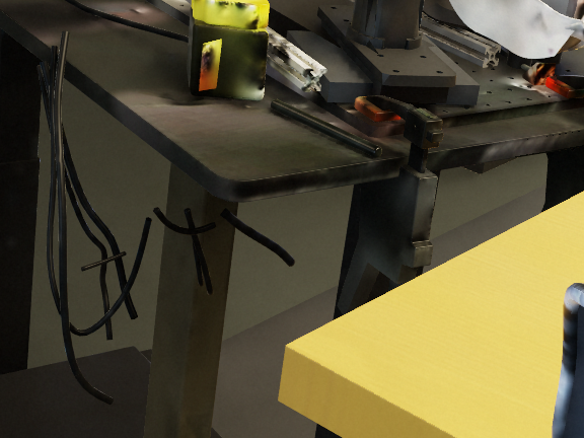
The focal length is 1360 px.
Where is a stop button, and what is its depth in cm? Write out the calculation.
Position in the image: (232, 4)
Opposite edges: (189, 21), (267, 26)
Size in the image = sqrt((267 - 189)^2 + (26 - 21)^2) = 78 px
Real size ≈ 6.8 cm
Depth = focal length * real size / size in the image = 1360 * 6.8 / 78 = 118.6 cm
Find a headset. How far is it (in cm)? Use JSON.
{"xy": [536, 7], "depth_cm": 126.9}
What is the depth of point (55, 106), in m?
1.201
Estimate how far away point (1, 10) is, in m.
1.374
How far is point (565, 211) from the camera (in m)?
1.056
